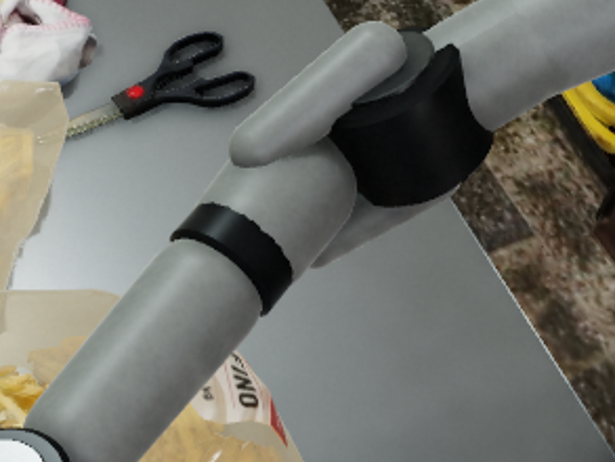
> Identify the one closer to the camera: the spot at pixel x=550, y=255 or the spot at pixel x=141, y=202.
spot at pixel x=141, y=202
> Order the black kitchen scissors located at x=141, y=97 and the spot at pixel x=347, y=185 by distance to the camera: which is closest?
spot at pixel x=347, y=185
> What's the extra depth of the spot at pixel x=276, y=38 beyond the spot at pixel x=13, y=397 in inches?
12.3
